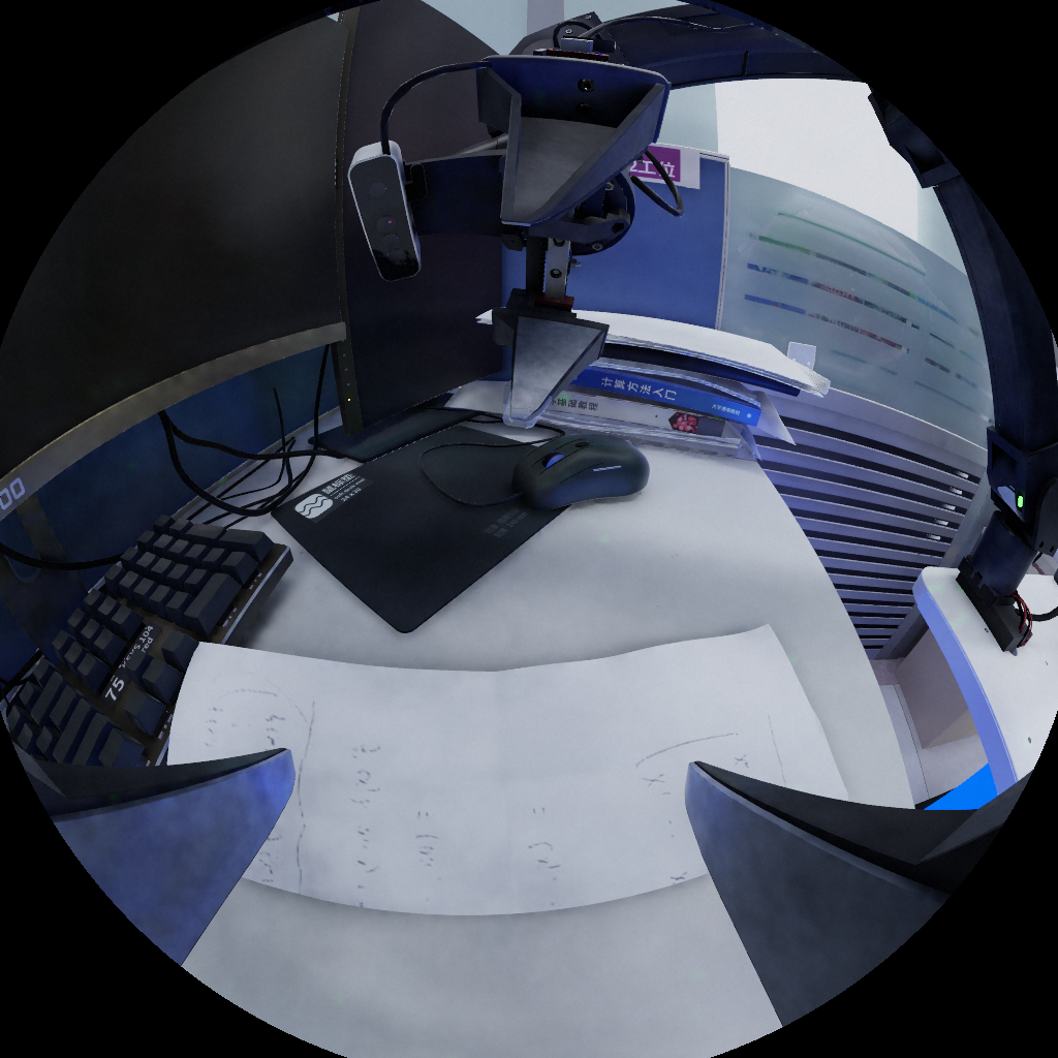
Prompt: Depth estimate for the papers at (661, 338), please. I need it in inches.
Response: Estimated at 14.7 in.

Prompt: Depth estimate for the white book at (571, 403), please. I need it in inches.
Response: Estimated at 15.9 in.

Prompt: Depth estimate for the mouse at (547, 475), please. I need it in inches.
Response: Estimated at 11.1 in.

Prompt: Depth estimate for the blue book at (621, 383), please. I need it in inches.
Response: Estimated at 14.8 in.

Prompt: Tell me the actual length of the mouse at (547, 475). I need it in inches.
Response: I'd say 4.4 in.

